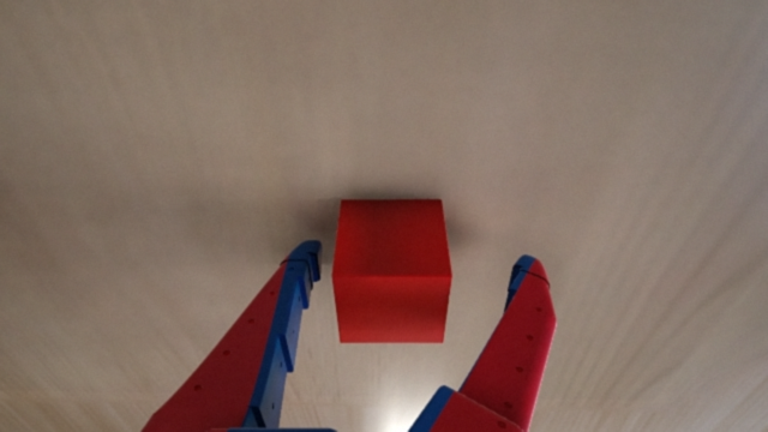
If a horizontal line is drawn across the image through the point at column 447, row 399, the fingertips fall above it.
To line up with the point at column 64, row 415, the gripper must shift left.
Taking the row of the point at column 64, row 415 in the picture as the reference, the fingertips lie above it.
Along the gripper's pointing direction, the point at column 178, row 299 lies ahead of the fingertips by 0.5 centimeters.
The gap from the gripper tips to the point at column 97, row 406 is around 18.0 centimeters.
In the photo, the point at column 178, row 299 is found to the left of the gripper.
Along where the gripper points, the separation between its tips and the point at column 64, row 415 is 0.7 centimeters.
